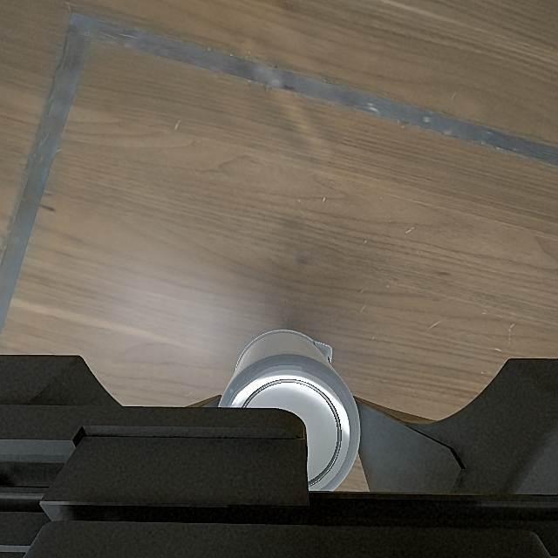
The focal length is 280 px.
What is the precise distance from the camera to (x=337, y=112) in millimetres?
254

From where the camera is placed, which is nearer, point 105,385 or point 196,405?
point 196,405

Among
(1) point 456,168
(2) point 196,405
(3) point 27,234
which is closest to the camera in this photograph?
(2) point 196,405

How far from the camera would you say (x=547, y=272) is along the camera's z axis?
0.264 meters

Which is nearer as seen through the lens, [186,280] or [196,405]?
[196,405]

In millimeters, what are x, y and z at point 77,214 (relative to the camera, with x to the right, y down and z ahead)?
(-169, -54, 235)

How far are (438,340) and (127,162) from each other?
1.033 ft

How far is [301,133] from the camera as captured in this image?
0.822 ft

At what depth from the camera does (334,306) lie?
9.80 inches

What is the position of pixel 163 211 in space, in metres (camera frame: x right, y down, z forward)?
(-0.099, -0.058, 0.240)

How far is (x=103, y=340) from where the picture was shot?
0.769 ft

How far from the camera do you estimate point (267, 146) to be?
0.248m

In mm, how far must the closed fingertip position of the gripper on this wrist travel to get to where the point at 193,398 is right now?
119

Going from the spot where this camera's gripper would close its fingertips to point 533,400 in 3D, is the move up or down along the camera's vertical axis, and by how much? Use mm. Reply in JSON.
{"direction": "up", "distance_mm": 47}

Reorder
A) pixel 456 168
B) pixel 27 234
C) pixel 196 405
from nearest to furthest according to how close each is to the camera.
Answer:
pixel 196 405, pixel 27 234, pixel 456 168

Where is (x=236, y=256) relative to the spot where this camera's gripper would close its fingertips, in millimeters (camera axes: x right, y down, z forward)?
(-40, -86, 92)

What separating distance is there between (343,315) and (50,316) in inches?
9.71

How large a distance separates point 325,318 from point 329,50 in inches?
9.56

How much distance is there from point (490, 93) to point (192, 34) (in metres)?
0.279

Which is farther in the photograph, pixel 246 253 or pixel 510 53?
pixel 510 53

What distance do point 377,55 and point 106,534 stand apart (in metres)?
0.343

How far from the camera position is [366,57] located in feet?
0.842

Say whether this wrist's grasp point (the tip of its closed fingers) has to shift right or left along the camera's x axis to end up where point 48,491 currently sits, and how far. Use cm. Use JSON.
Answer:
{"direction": "left", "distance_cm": 2.8}

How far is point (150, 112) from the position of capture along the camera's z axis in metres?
0.242

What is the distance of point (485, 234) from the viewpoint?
0.261 metres

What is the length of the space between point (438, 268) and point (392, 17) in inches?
9.29

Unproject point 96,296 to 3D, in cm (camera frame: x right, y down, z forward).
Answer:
(-15.3, 1.5, 23.5)
